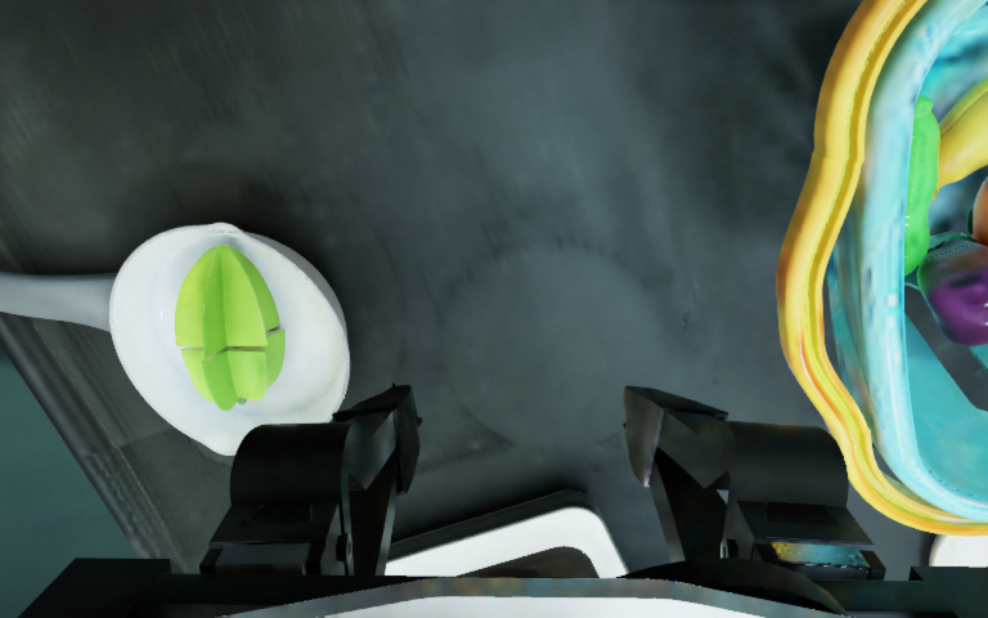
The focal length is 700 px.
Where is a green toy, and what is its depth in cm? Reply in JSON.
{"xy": [234, 309], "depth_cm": 32.2}
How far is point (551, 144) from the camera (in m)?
0.315
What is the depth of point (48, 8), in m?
0.306
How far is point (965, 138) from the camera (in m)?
0.277
